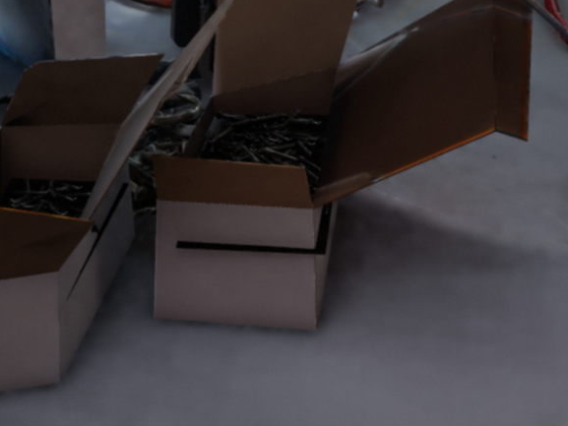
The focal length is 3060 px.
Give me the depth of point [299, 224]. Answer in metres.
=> 1.27 m
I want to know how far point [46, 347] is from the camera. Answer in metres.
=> 1.26 m
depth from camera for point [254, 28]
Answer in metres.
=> 1.36 m
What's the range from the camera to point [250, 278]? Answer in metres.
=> 1.29 m
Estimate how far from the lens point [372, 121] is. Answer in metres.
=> 1.29 m
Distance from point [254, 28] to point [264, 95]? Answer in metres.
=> 0.03 m
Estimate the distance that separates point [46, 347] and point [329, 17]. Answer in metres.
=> 0.21 m
